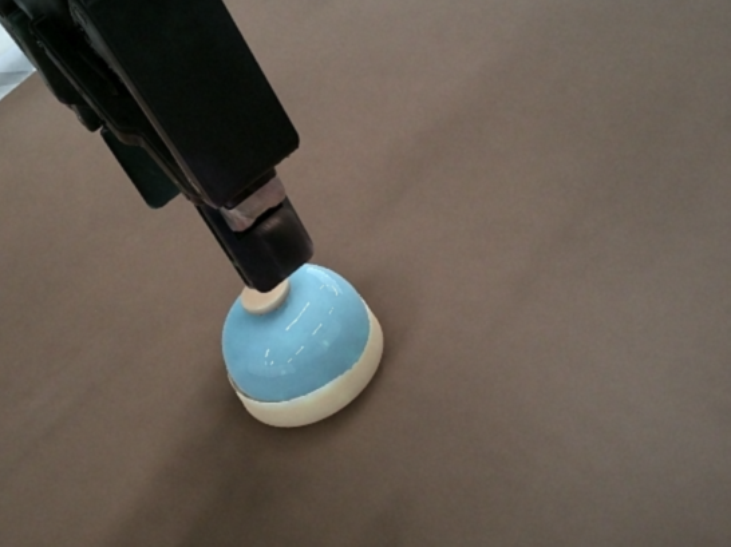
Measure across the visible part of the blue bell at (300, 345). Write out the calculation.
Real size ~ 6.2 cm
Opposite edges: (227, 374), (376, 317)
Apparent size = sqrt((376 - 227)**2 + (374 - 317)**2) = 160 px
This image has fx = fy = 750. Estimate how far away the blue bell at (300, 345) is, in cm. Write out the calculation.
Depth = focal length * real size / apparent size = 750 * 6.2 / 160 = 29.1 cm
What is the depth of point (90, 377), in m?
0.369
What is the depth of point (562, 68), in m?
0.391
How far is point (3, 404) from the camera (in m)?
0.384
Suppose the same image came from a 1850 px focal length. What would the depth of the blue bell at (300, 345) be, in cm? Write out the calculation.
Depth = focal length * real size / apparent size = 1850 * 6.2 / 160 = 71.7 cm
